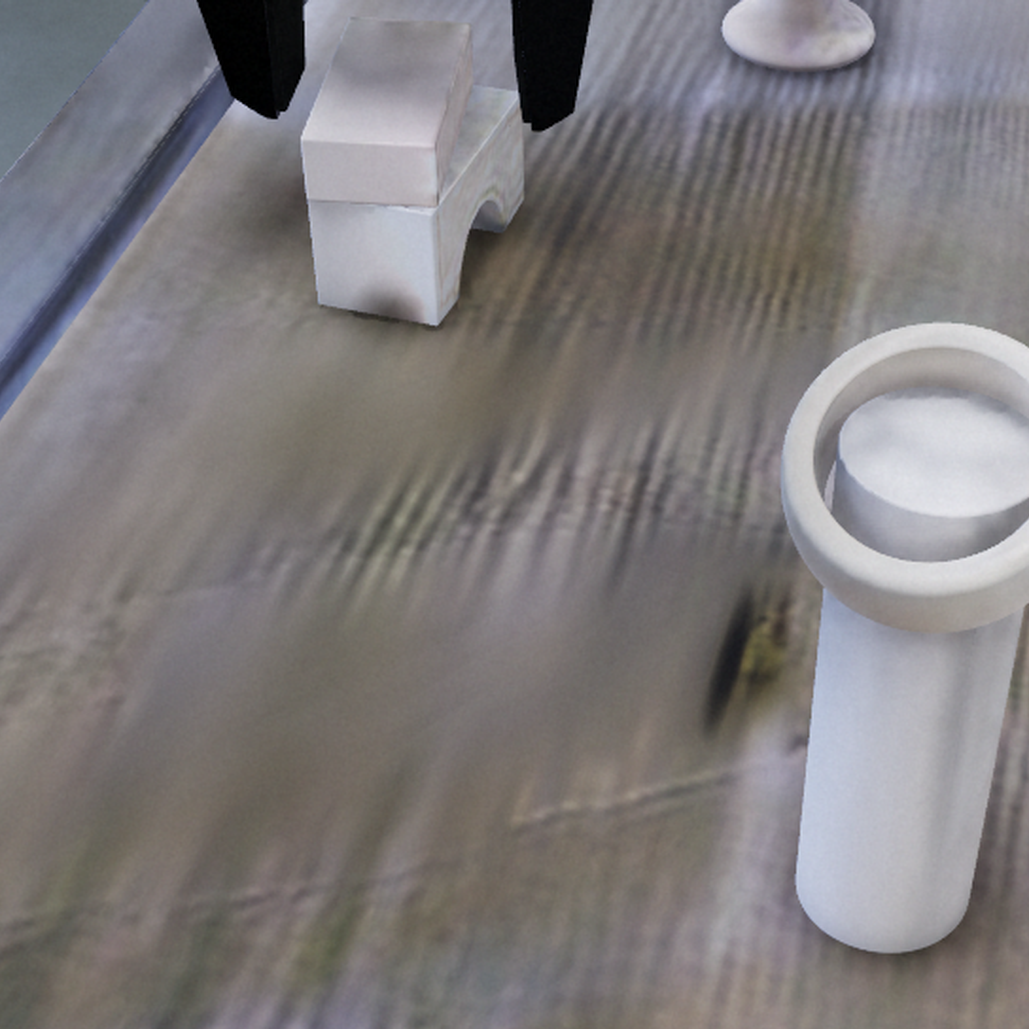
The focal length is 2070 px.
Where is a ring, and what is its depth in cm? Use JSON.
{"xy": [920, 360], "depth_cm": 28.7}
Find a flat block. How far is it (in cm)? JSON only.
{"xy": [358, 123], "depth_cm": 44.5}
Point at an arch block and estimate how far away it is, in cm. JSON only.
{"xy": [411, 252], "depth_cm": 45.7}
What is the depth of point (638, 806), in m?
0.36
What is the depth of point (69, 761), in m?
0.37
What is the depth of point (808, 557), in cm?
28.2
